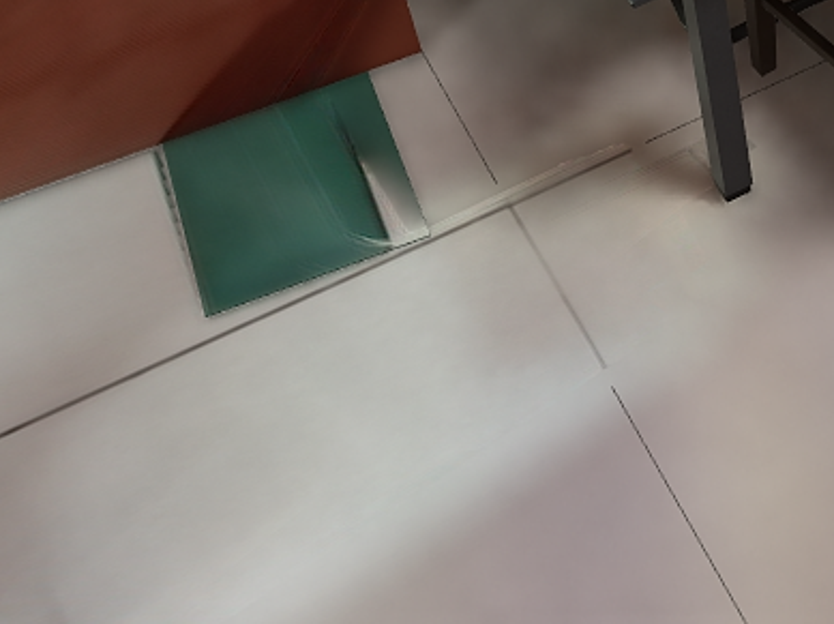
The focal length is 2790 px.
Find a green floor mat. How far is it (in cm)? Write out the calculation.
Location: (258, 221)
Endpoints: (184, 230), (398, 154)
Apparent size = √((398 − 184)² + (230 − 154)²) = 227 px
True size ≈ 31.7 cm
Distance from the camera = focal length × true size / apparent size = 2790 × 31.7 / 227 = 389.6 cm
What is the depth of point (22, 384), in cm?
377.7
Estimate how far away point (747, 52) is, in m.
3.954
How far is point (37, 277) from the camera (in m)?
3.882
